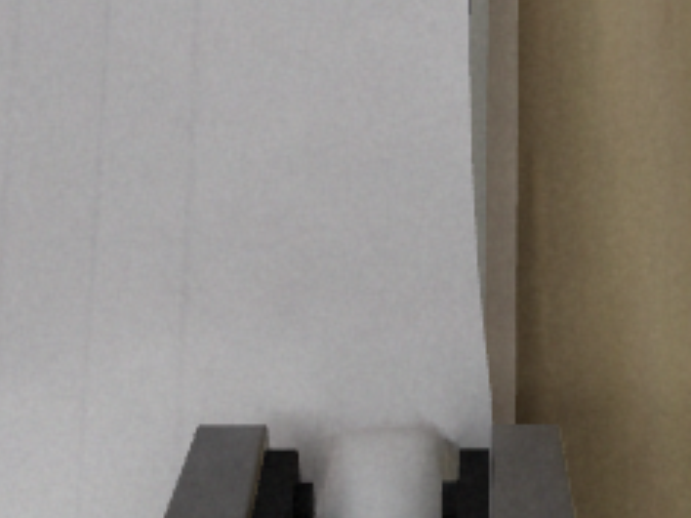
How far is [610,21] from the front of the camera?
0.177m

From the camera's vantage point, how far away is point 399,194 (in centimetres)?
13.1

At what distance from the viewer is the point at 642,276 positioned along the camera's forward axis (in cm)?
16.9

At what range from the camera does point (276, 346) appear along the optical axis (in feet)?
0.402

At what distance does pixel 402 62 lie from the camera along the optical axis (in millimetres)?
136

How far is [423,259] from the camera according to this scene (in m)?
0.127

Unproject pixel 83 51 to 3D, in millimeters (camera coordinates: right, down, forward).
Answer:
(-23, -18, 140)

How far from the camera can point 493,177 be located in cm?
17.1

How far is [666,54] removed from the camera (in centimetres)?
17.5

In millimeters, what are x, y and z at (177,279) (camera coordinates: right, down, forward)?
(-14, 2, 130)

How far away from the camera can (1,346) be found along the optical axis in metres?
0.133

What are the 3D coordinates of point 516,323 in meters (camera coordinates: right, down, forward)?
(0.019, 0.007, 0.169)
